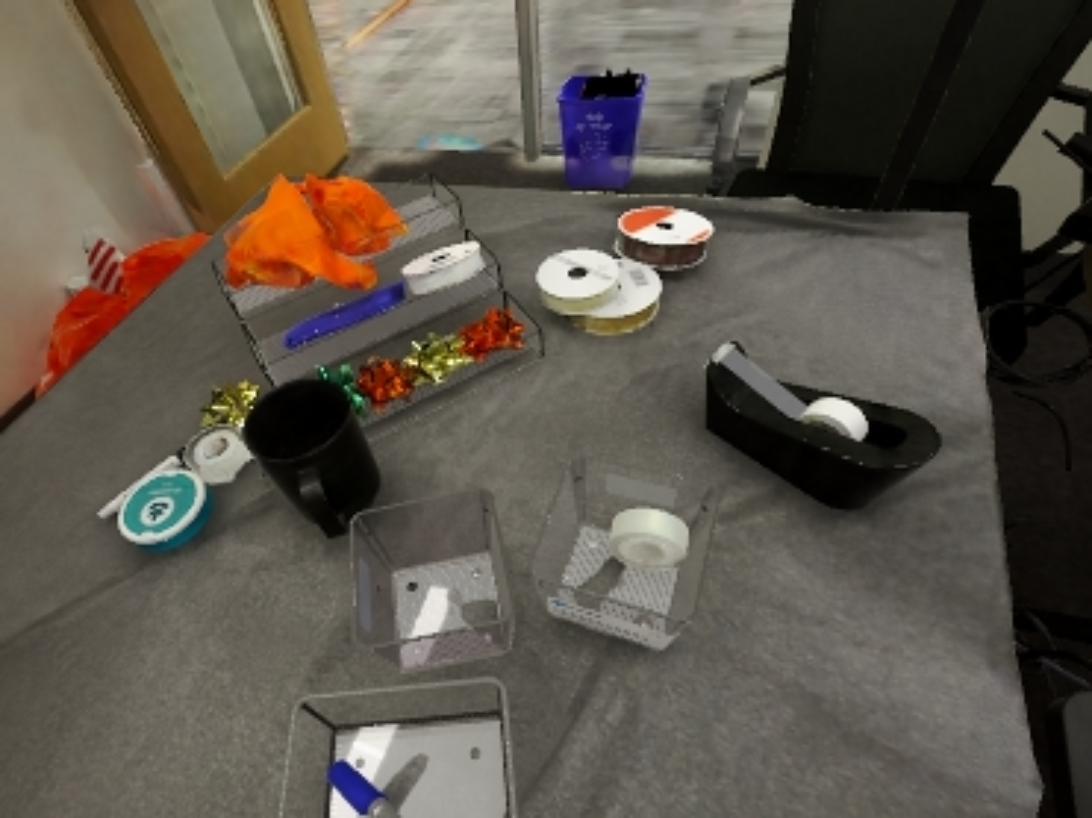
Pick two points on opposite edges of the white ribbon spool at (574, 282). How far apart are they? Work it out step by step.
Physical span ≈ 7.8 cm
Opposite edges: (538, 282), (618, 282)
Span in the image = 618 - 538 = 80 px
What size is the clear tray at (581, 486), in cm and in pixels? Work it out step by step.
Physical span ≈ 10.2 cm
Opposite edges: (539, 534), (705, 571)
Span in the image = √((705 - 539)² + (571 - 534)²) = 170 px
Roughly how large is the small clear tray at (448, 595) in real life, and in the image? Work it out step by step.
Physical span ≈ 11.2 cm
Opposite edges: (409, 500), (442, 664)
Span in the image = √((442 - 409)² + (664 - 500)²) = 167 px
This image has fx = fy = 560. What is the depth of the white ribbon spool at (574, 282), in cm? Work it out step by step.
Depth = focal length · physical span / span in the image = 560 · 7.8 / 80 = 54.6 cm
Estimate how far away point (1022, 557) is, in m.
1.087
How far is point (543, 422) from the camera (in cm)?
51.4
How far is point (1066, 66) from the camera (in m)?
0.871
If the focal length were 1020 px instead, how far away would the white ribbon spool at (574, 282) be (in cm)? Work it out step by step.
Depth = focal length · physical span / span in the image = 1020 · 7.8 / 80 = 99.5 cm
